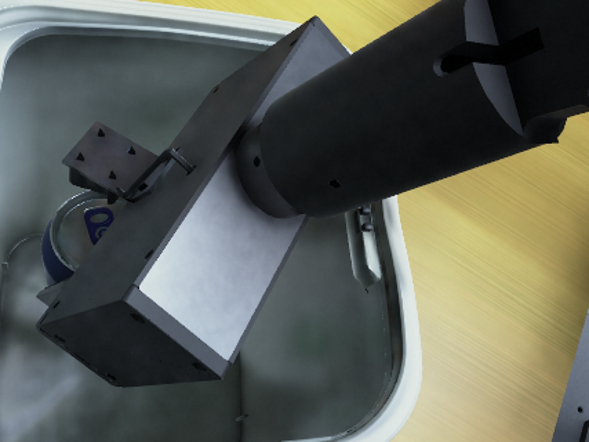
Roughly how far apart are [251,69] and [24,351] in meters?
0.334

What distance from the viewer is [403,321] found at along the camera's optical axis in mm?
297

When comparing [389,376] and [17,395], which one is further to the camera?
[17,395]

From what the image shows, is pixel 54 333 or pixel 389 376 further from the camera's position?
pixel 389 376

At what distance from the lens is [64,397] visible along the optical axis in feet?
1.673

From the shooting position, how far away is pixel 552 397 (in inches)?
25.61

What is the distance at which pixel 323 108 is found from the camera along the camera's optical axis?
19.6 centimetres

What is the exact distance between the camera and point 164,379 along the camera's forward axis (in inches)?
9.39

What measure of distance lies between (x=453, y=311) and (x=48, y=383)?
14.91 inches

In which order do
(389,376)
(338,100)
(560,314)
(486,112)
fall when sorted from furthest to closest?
(560,314)
(389,376)
(338,100)
(486,112)

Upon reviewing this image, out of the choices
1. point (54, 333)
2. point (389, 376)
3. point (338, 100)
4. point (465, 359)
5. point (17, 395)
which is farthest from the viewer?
point (465, 359)

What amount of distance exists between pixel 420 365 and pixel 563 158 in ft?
1.865

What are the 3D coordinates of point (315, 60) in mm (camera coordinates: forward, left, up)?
(278, -9, 68)

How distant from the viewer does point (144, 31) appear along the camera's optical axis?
32.4 centimetres

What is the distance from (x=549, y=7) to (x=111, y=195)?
201mm

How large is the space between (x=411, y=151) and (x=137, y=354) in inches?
4.74

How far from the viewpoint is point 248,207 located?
0.778ft

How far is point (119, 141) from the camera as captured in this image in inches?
11.68

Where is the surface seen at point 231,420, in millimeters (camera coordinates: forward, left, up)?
(544, 53, -165)

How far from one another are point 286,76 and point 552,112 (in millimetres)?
128

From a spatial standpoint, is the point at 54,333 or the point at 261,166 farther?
the point at 54,333

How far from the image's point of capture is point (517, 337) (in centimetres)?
66.4

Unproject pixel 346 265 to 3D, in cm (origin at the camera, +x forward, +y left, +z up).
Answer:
(36.7, -2.9, -2.5)
